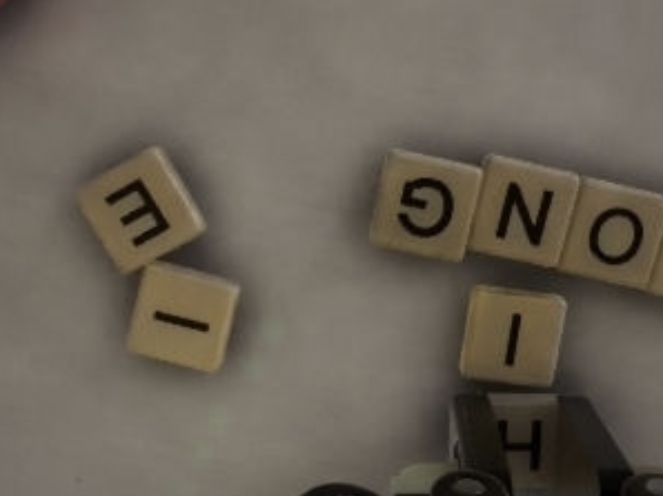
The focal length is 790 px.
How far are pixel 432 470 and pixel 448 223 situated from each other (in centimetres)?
4.8

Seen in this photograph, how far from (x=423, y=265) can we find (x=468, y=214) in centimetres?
1.5

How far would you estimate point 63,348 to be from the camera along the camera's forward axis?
169 millimetres

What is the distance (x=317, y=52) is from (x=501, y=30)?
3.6cm

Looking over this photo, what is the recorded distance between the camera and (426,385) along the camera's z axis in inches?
6.56

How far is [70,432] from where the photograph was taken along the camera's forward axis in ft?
0.567

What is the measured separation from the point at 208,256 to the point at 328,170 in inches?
1.20

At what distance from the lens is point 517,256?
0.507 ft

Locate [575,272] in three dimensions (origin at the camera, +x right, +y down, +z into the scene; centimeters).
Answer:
(4.9, 0.5, 15.5)

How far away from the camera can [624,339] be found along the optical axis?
162 mm

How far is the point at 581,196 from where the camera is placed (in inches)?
5.96

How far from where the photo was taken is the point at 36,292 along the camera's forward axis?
167 millimetres

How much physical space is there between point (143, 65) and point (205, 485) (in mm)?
90

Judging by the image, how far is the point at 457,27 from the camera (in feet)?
0.499

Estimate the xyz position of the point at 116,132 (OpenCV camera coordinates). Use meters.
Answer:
(-0.042, -0.023, 0.160)

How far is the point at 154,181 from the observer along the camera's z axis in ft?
0.511

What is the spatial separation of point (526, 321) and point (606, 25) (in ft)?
0.197

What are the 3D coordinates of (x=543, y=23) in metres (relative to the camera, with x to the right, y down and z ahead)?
(0.041, -0.044, 0.151)
